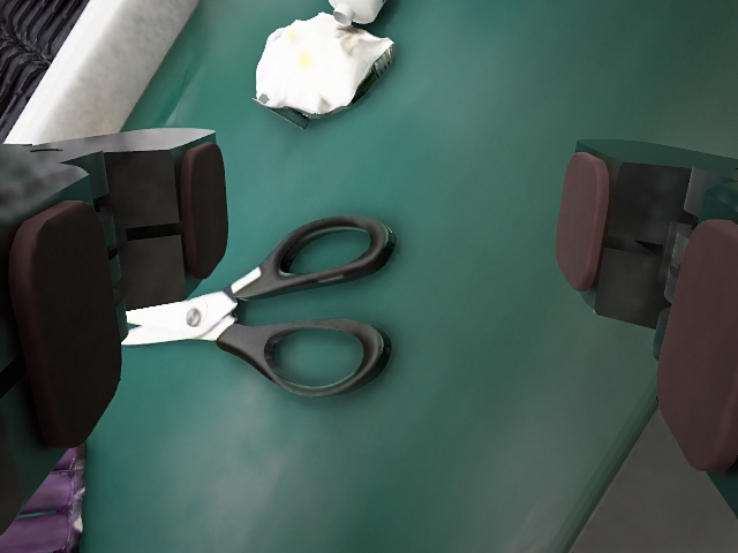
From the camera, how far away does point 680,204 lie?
103mm

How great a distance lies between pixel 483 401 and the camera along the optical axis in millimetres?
224

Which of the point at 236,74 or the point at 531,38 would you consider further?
the point at 236,74

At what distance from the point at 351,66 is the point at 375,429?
0.186m

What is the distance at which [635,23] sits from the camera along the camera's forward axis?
236mm

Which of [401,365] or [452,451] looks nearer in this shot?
[452,451]

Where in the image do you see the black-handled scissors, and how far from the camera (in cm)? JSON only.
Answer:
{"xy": [212, 326], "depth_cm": 29.9}

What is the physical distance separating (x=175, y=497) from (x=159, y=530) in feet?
0.063

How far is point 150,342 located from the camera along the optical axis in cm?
32.4

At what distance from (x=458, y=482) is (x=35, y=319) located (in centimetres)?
19.3

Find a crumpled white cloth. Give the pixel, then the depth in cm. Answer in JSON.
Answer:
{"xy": [325, 65], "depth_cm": 29.1}

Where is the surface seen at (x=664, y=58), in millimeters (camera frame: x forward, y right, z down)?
(226, 123, -91)

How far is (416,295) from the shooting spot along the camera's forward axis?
0.826 feet

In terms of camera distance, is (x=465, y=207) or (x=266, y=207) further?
(x=266, y=207)

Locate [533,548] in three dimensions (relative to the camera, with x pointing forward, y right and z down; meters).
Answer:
(0.201, 0.061, 0.101)

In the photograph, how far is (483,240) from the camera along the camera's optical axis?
243 mm

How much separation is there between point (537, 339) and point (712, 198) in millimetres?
152

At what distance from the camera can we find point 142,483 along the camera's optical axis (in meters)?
0.303

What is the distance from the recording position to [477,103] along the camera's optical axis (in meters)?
0.264
